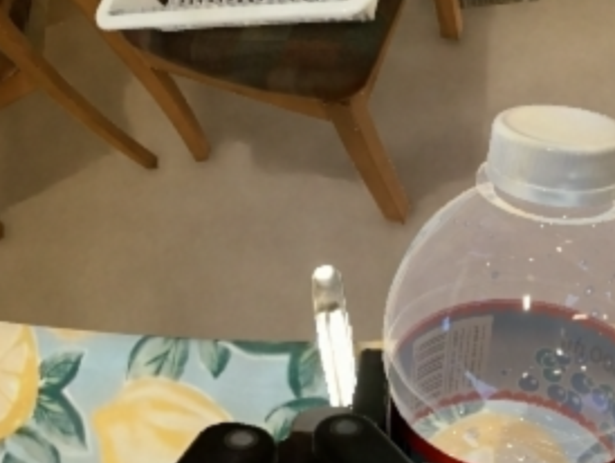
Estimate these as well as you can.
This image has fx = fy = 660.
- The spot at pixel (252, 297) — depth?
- 118.3cm
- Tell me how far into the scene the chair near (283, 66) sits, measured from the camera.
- 76.6cm
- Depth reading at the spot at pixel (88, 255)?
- 132.3cm
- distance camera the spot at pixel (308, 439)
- 12.4cm
